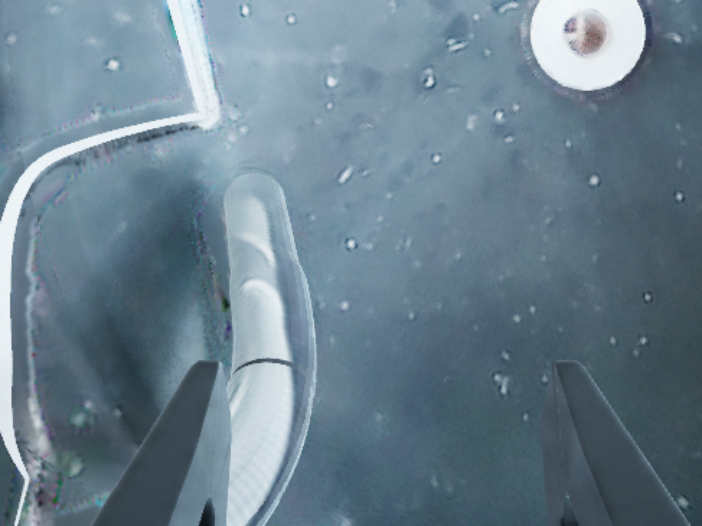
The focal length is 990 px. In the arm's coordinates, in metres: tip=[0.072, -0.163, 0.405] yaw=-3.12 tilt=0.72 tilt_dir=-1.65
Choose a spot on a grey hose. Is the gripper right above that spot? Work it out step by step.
Grey hose: at (264, 320)
Where the gripper would land: (318, 222)
Error right in the picture ≈ -0.020 m
Error up in the picture ≈ -0.021 m
Picture right, in the arm's axes = (cos(yaw), sin(yaw)) = (cos(-3.12), sin(-3.12)) = (-1.000, -0.022)
Picture up, in the arm's axes = (-sin(yaw), cos(yaw)) = (0.022, -1.000)
Move = error right × picture right + error up × picture up = -0.020 × (-1.000, -0.022) + (-0.021) × (0.022, -1.000) = (0.020, 0.021) m
New position = tip + move = (0.072, -0.163) + (0.020, 0.021) = (0.092, -0.142) m
Distance to move = √(0.020² + 0.021²) = 0.029 m
Lined up (within 0.02 m)? 0.029 ≥ 0.02, so no
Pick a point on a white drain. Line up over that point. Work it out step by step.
White drain: at (574, 23)
Where the gripper would land: (318, 222)
Error right in the picture ≈ 0.135 m
Error up in the picture ≈ 0.097 m
Picture right, in the arm's axes = (cos(yaw), sin(yaw)) = (cos(-3.12), sin(-3.12)) = (-1.000, -0.022)
Picture up, in the arm's axes = (-sin(yaw), cos(yaw)) = (0.022, -1.000)
Move = error right × picture right + error up × picture up = 0.135 × (-1.000, -0.022) + 0.097 × (0.022, -1.000) = (-0.133, -0.100) m
New position = tip + move = (0.072, -0.163) + (-0.133, -0.100) = (-0.061, -0.263) m
Distance to move = √((-0.133)² + (-0.100)²) = 0.166 m
Lined up already (within 0.02 m)? 0.166 ≥ 0.02, so no
